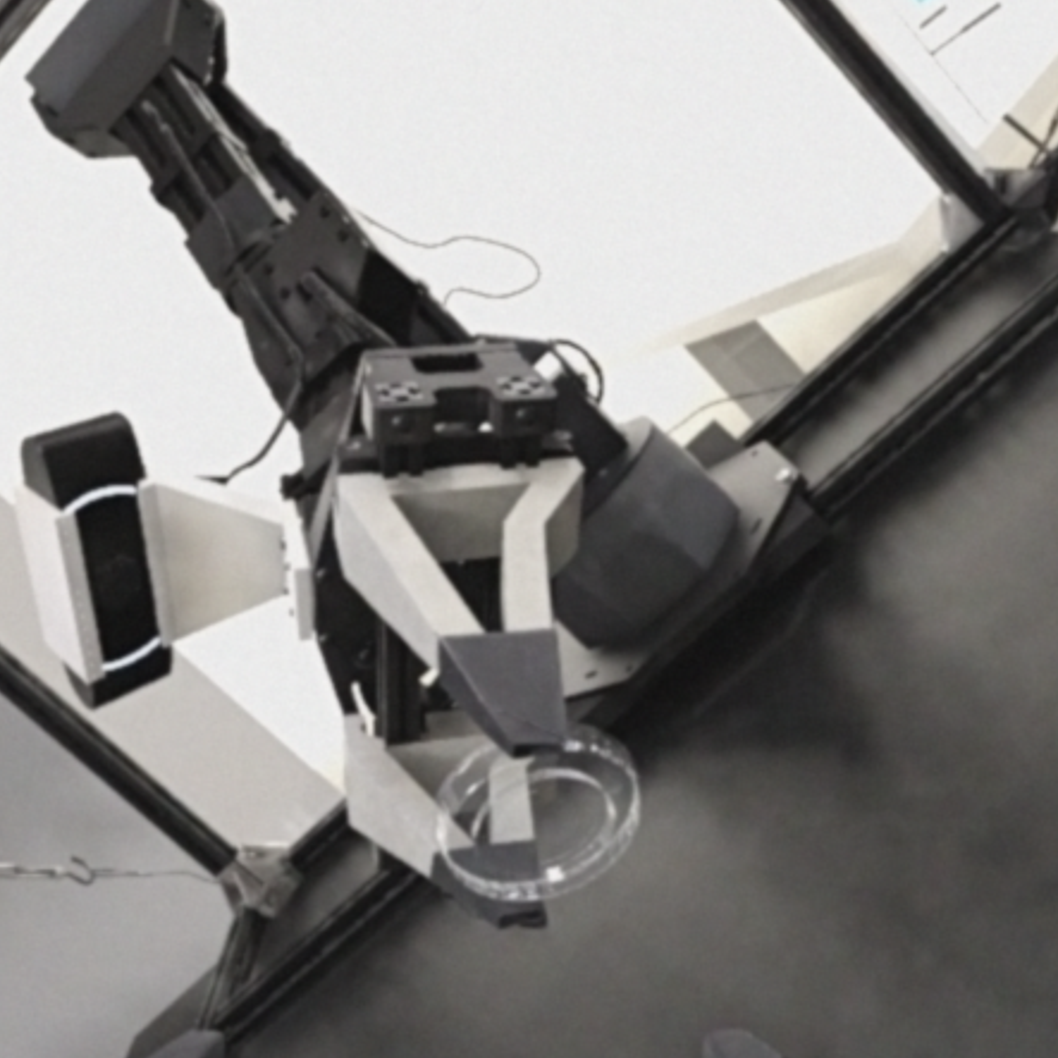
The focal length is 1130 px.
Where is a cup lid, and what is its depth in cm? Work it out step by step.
Pixel: (569, 834)
Endpoints: (432, 840), (637, 790)
Apparent span = √((637 - 432)² + (840 - 790)²) = 211 px
Actual span ≈ 4.5 cm
Distance from the camera = focal length · actual span / apparent span = 1130 · 4.5 / 211 = 24.1 cm
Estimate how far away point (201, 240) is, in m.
0.482
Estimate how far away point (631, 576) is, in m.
0.634
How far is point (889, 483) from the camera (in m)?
0.627
